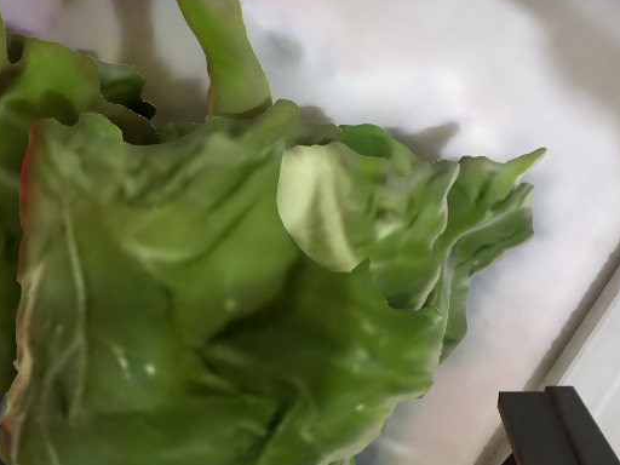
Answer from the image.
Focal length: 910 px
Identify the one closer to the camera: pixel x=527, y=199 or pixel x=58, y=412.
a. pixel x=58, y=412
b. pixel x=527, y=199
a.
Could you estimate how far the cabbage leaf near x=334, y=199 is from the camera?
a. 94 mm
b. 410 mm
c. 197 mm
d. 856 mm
c.
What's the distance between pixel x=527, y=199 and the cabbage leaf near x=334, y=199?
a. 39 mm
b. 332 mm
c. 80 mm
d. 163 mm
c.
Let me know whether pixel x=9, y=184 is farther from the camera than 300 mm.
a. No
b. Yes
a.
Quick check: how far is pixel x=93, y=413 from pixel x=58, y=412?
9 mm
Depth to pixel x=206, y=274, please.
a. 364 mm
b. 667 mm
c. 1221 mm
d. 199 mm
d.
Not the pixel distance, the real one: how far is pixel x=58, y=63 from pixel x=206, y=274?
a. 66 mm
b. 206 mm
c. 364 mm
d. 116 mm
a.
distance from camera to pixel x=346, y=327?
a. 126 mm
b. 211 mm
b.
